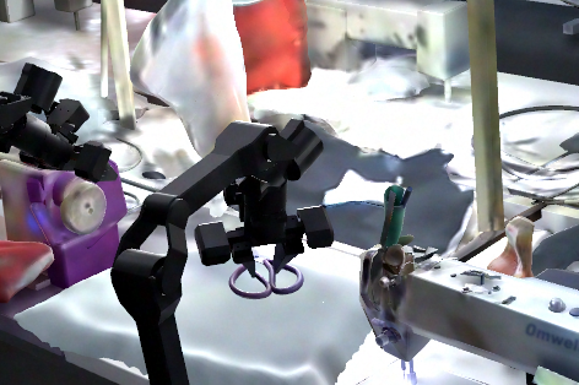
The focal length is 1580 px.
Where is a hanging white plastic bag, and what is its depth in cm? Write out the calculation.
Position in the image: (172, 54)
Endpoints: (130, 63), (240, 41)
Apparent size = √((240 − 130)² + (63 − 41)²) = 112 px
True size ≈ 21.1 cm
Depth = focal length × true size / apparent size = 1580 × 21.1 / 112 = 297.7 cm
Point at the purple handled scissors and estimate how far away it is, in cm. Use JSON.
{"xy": [281, 291], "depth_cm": 219.4}
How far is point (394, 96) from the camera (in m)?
3.545
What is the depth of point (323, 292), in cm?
262.7
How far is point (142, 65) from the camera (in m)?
2.856
